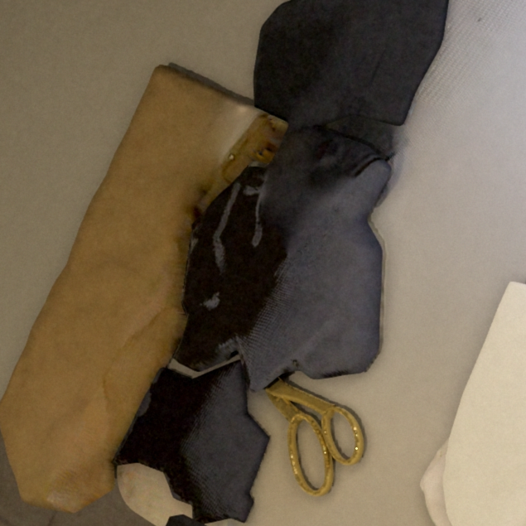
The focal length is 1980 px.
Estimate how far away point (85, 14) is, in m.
1.651
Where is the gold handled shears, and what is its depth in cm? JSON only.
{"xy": [282, 402], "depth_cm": 141.2}
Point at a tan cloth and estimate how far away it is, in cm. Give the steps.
Position in the image: (181, 116)
Endpoints: (26, 503), (224, 91)
Size in pixels = √((224 − 26)² + (503 − 91)²) = 457 px
Physical size ≈ 35.1 cm
Depth = focal length × physical size ÷ size in pixels = 1980 × 35.1 ÷ 457 = 152.1 cm
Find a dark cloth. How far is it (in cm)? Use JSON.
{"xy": [190, 427], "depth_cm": 146.3}
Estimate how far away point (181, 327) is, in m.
1.491
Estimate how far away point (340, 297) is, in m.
1.385
